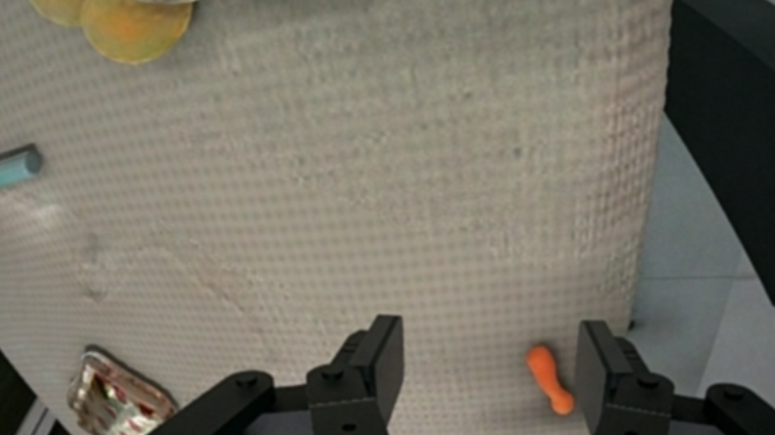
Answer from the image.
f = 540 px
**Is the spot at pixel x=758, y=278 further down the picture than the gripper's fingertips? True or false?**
false

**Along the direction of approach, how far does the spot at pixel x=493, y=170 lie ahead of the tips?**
0.145m

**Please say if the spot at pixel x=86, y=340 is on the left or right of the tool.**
left

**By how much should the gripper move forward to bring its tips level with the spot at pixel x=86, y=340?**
0.213m

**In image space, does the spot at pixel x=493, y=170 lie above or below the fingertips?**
above

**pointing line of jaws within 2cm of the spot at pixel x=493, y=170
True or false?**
false

